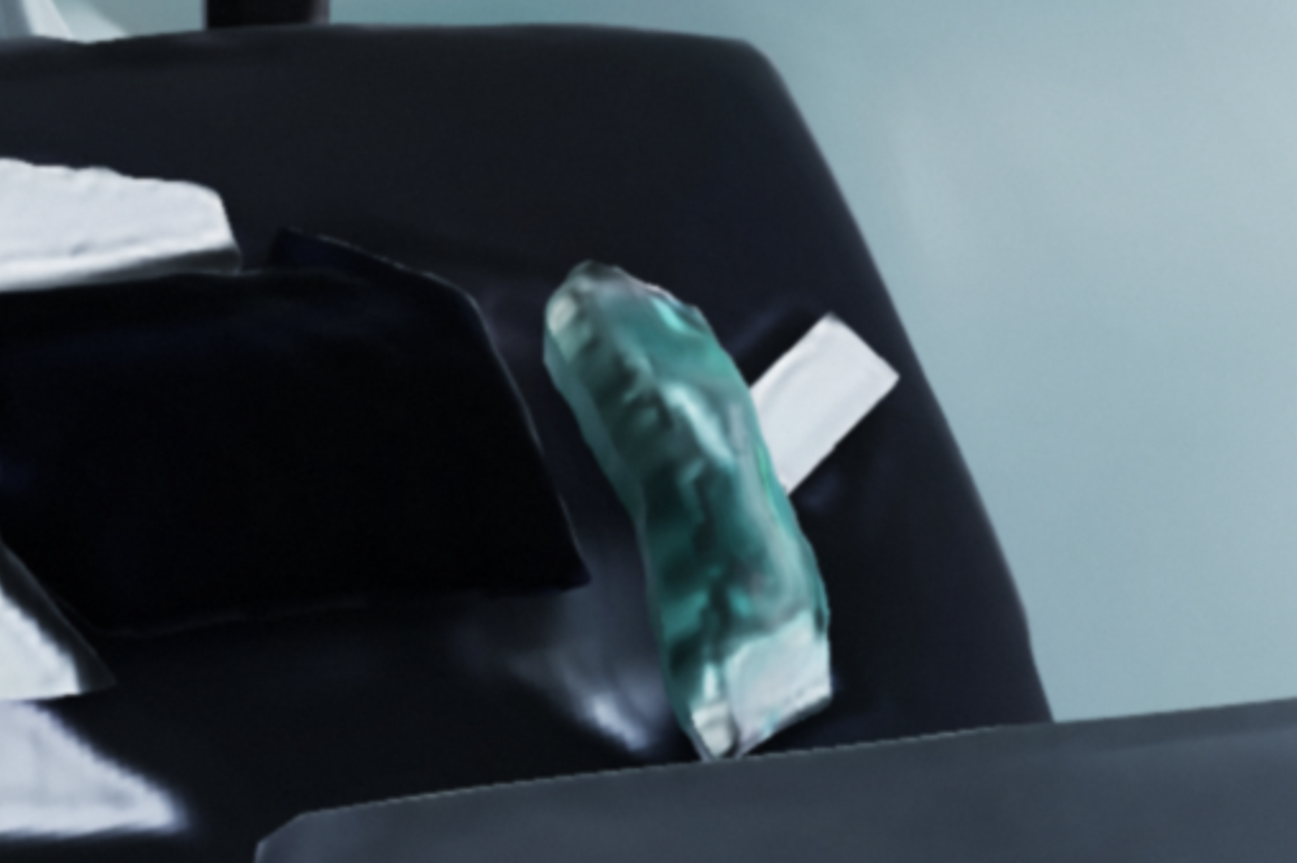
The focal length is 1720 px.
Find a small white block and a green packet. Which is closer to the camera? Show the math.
Small white block: at (792, 417), depth ≈ 67.5 cm
Green packet: at (726, 642), depth ≈ 56.7 cm
Compare the depths: 56.7 < 67.5
Answer: green packet
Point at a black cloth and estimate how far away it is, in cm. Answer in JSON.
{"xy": [208, 394], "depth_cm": 57.7}
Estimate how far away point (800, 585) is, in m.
0.591
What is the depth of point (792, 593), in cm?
58.7
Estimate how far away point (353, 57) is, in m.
0.764
